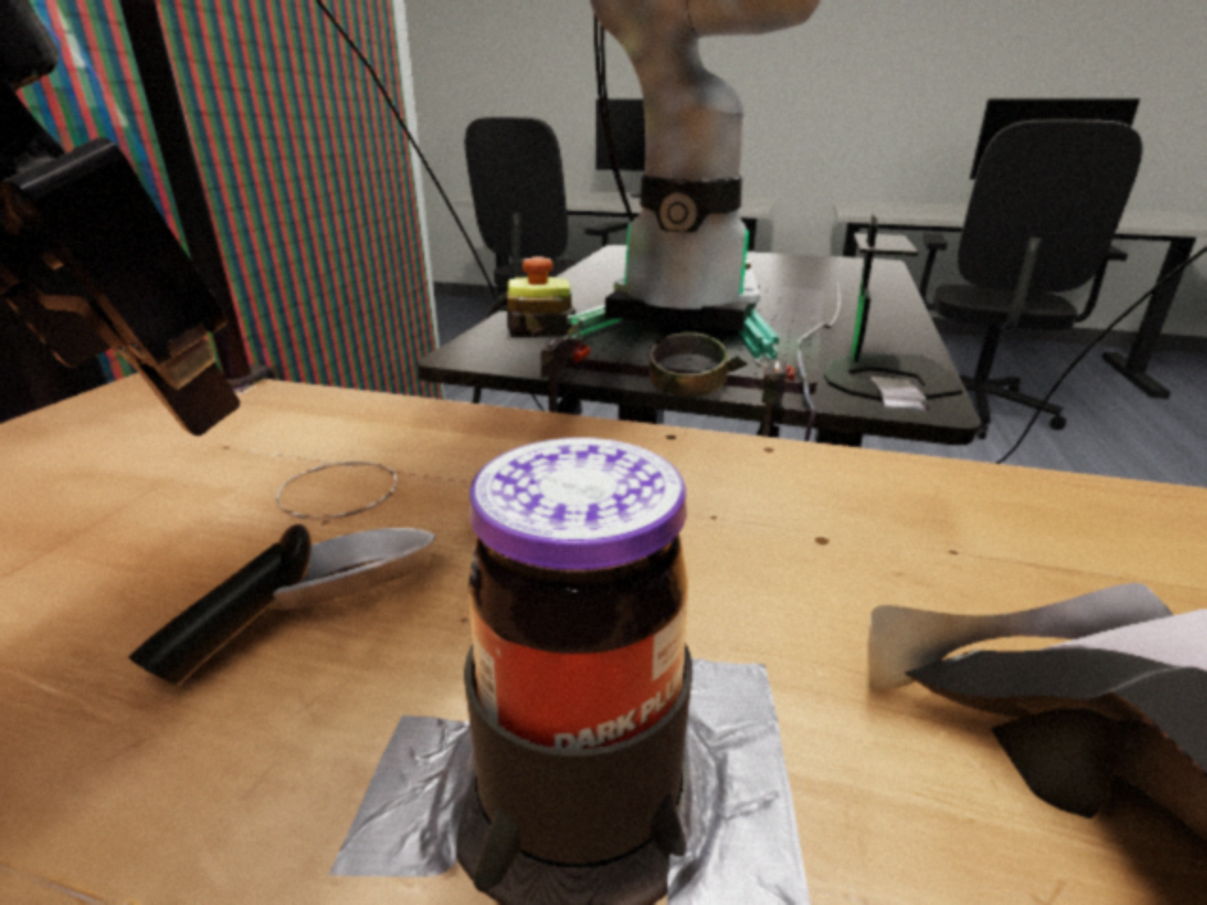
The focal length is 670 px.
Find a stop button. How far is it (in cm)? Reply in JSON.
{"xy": [534, 304], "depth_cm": 85.3}
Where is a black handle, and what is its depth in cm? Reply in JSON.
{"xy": [170, 651], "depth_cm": 30.1}
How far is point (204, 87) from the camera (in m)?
1.02
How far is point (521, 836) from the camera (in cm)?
22.8
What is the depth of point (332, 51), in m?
1.29
